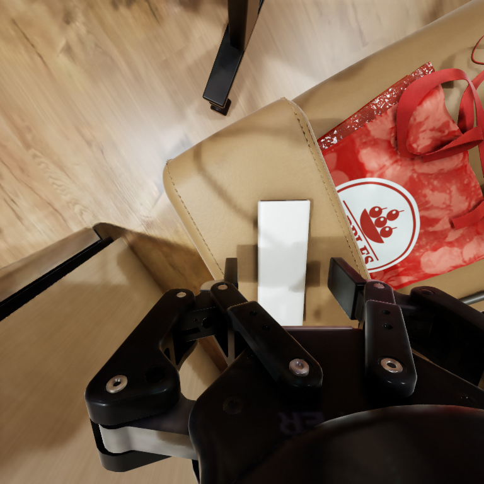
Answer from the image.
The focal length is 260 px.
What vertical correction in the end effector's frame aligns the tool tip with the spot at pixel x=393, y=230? Move 1.6 inches down.
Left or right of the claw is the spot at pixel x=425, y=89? My answer: right.
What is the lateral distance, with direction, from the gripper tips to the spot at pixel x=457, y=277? 13.7 inches right or so.
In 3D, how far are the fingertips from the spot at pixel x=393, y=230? About 11.8 inches from the spot at pixel x=393, y=230.
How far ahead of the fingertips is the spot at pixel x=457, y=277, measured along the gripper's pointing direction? Still 9.6 inches.
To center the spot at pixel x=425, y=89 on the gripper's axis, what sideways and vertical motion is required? Shift 7.7 inches right and 5.6 inches up.
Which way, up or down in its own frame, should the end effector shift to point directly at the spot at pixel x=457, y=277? It's down.
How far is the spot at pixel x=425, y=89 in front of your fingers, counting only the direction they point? Looks like 7.6 inches.
